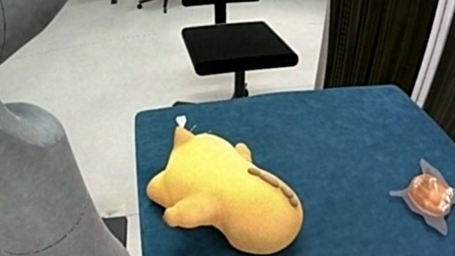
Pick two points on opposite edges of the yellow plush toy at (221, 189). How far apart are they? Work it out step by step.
True size: about 17.2 cm
Opposite edges: (167, 166), (301, 224)
Apparent size = sqrt((301 - 167)^2 + (224 - 166)^2) = 146 px
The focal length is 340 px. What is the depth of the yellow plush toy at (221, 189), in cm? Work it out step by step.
Distance = focal length * true size / apparent size = 340 * 17.2 / 146 = 40.1 cm
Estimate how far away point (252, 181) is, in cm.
37.5
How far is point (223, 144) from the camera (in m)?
0.414
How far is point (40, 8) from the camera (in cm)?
19.7
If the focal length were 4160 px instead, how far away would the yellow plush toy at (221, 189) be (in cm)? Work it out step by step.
Distance = focal length * true size / apparent size = 4160 * 17.2 / 146 = 490.1 cm
